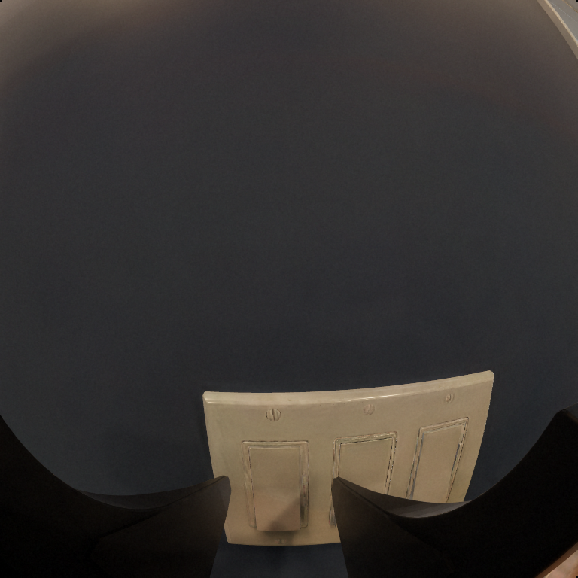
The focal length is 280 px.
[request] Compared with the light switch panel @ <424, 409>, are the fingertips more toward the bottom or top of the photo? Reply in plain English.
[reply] The fingertips are closer to the bottom edge than the light switch panel @ <424, 409>.
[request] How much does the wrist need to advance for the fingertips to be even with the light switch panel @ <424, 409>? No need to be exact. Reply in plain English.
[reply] Close to 1 inch.
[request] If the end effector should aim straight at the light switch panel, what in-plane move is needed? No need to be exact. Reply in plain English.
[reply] Adjust 3 inches to the right and 1 inch up.
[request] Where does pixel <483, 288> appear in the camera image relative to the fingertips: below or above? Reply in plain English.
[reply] Pixel <483, 288> appears above the fingertips in the camera image.
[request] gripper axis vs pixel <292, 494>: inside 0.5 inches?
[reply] No.
